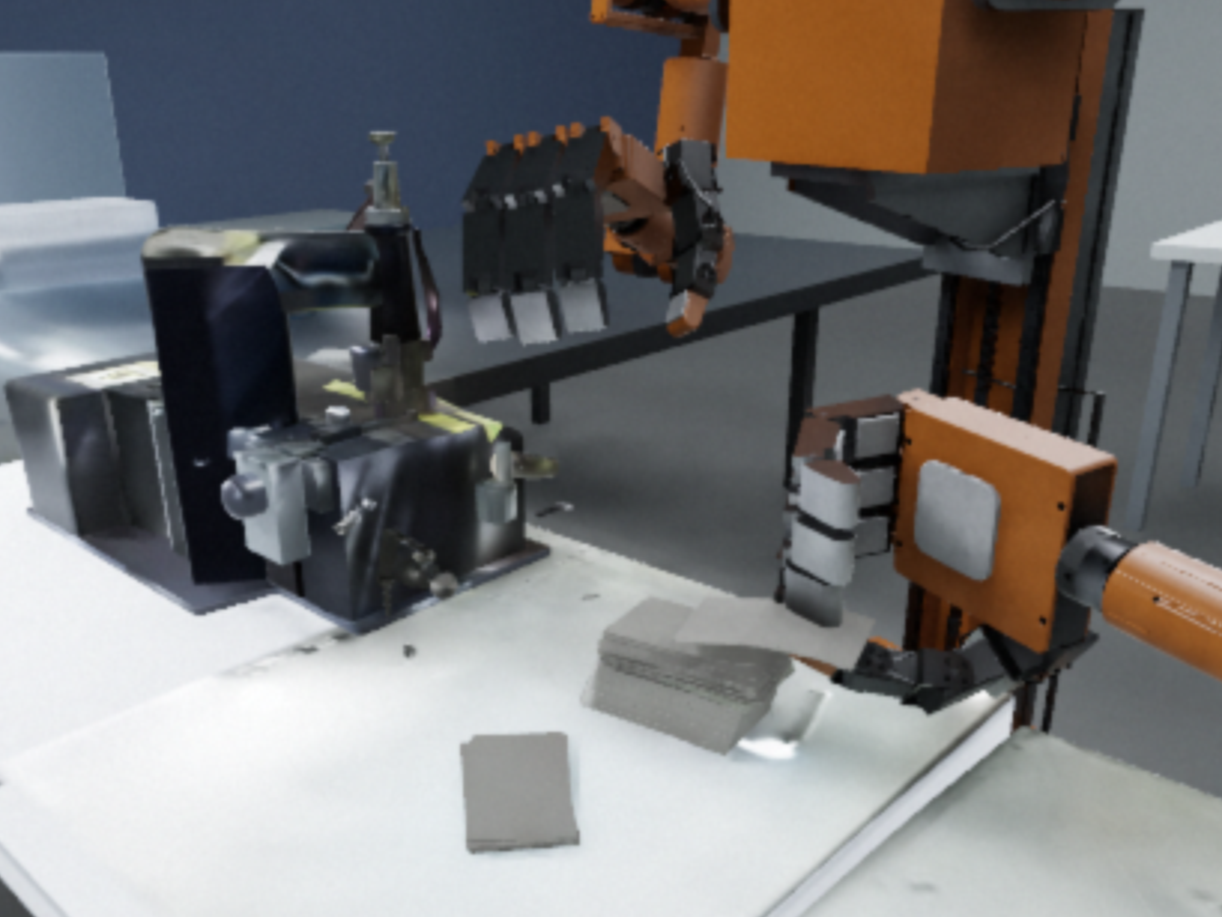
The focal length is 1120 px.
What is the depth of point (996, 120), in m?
0.943
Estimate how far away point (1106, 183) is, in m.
1.168
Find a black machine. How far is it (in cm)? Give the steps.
Location: (231, 422)
Endpoints: (180, 227), (356, 636)
Size in pixels = sqrt((356 - 180)**2 + (636 - 227)**2) = 445 px
True size ~ 34.2 cm
Depth = focal length * true size / size in pixels = 1120 * 34.2 / 445 = 86.1 cm
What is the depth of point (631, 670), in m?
0.725
